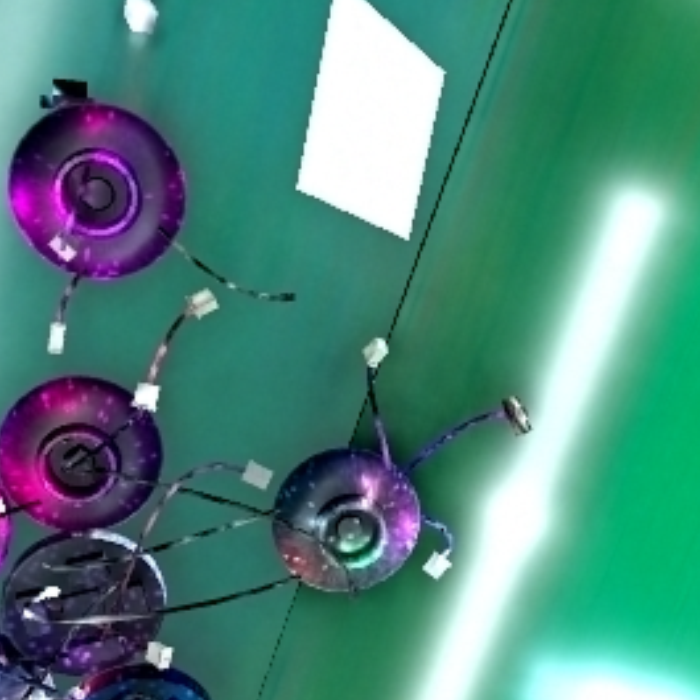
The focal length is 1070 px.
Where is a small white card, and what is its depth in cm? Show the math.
Location: (357, 136)
Endpoints: (354, 213), (390, 24)
Apparent span = √((390 - 354)² + (213 - 24)²) = 192 px
Actual span ≈ 4.8 cm
Distance from the camera = focal length × actual span / apparent span = 1070 × 4.8 / 192 = 26.8 cm
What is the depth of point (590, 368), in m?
0.315
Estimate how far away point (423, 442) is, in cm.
31.0
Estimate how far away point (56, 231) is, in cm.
25.8
